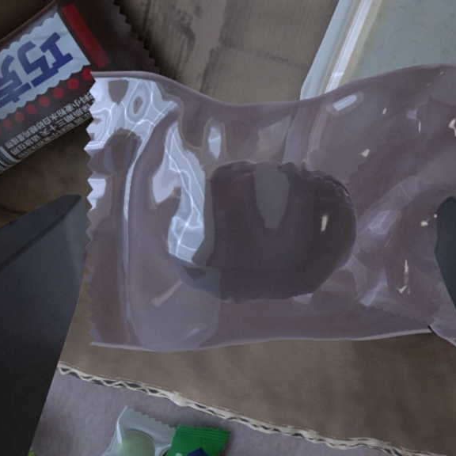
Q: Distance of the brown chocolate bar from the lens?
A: About 6.2 inches.
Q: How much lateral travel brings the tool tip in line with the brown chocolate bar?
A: Left 2.8 inches.
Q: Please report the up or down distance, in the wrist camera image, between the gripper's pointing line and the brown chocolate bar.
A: Up 0.3 inches.
